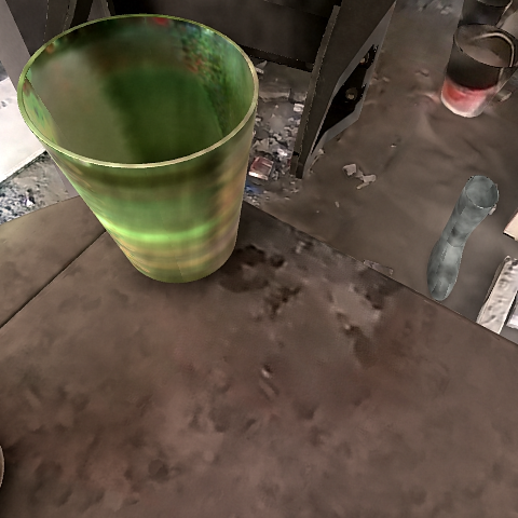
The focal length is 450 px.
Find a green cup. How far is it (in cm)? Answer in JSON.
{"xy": [95, 98], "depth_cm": 15.8}
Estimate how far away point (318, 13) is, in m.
0.198
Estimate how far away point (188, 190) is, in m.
0.132
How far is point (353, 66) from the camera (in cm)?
18.2
